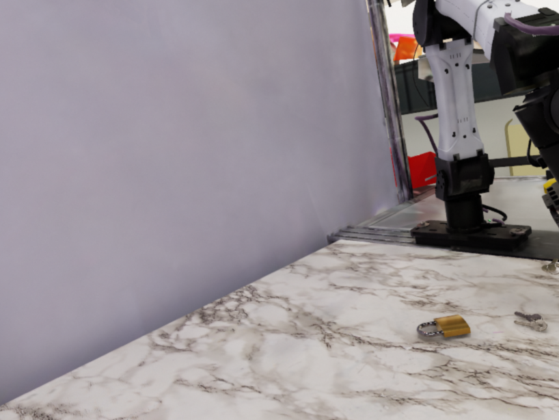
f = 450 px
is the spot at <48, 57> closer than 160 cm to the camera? Yes.
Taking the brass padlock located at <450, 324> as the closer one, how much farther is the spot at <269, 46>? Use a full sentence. The offset in depth of the spot at <269, 46> relative to the brass padlock located at <450, 324> is 38.2 cm.
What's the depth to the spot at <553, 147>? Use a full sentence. The camera sees the spot at <553, 147> at a depth of 50.6 cm.
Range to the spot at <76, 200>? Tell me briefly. The depth at the spot at <76, 200> is 68.9 cm.
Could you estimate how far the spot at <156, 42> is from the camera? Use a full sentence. Relative to the camera, the spot at <156, 42> sits at a depth of 76.9 cm.
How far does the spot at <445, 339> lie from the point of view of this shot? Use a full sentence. From the viewpoint of this photo, the spot at <445, 339> is 54.9 cm away.
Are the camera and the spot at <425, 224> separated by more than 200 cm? No.
